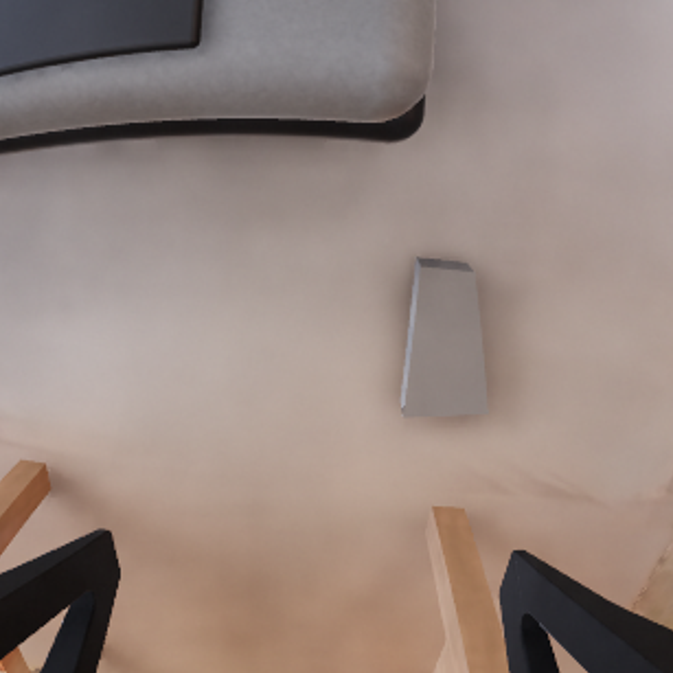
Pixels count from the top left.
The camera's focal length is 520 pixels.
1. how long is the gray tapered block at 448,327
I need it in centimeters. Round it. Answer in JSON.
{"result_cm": 15}
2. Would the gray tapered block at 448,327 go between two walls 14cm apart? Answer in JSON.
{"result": true}
